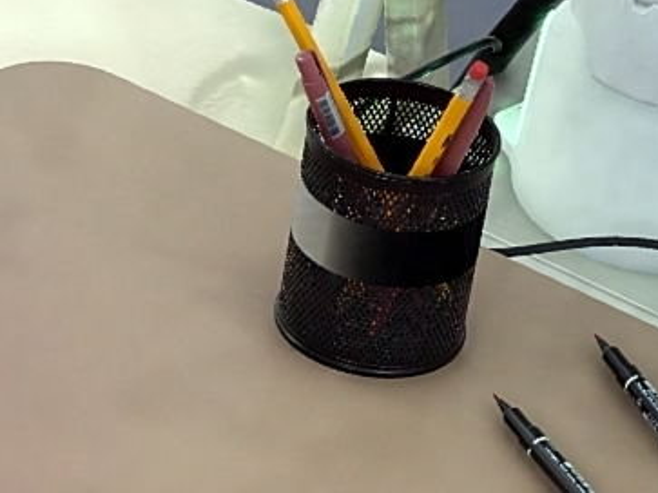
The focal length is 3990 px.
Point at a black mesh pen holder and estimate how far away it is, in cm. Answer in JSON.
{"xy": [446, 254], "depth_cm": 165.2}
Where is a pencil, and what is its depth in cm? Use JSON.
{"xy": [457, 107], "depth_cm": 160.6}
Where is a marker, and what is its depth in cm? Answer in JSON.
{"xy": [566, 481], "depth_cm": 160.8}
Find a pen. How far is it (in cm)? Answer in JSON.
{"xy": [463, 131], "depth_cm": 161.7}
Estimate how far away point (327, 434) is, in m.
1.626
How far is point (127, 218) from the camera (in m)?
1.747
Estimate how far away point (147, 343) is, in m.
1.662
